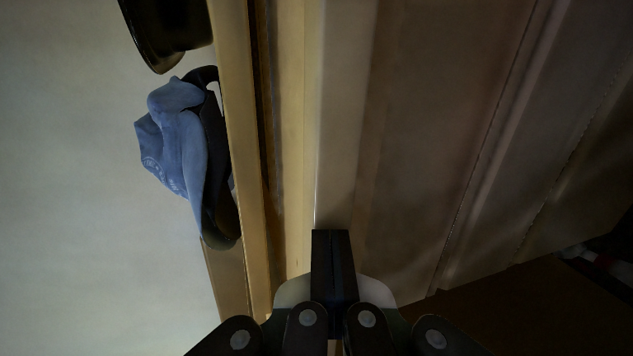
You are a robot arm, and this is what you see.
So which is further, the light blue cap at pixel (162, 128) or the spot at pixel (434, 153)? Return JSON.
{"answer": "light blue cap at pixel (162, 128)"}
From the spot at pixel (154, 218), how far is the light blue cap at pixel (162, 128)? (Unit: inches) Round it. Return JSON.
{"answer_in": 23}
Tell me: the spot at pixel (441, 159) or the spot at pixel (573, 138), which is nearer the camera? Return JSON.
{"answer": "spot at pixel (441, 159)"}
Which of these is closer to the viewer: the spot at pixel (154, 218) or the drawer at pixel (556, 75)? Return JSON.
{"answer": "drawer at pixel (556, 75)"}
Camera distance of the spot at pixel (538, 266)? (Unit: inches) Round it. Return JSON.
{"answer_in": 20}
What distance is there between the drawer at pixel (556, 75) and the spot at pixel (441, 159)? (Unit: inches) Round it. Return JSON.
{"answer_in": 5}
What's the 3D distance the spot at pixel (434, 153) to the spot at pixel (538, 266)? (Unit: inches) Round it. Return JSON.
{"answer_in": 21}
